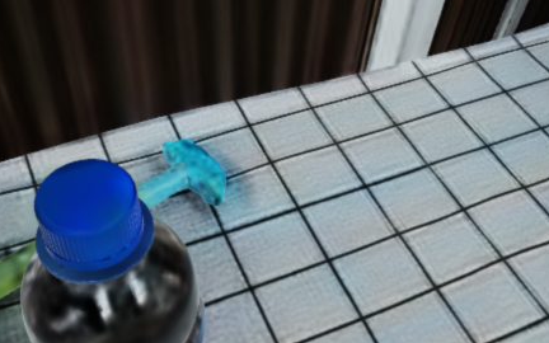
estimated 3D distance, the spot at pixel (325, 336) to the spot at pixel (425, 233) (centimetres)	9
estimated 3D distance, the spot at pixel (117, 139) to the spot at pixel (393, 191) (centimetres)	18
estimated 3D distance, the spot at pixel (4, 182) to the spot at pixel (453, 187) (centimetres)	27
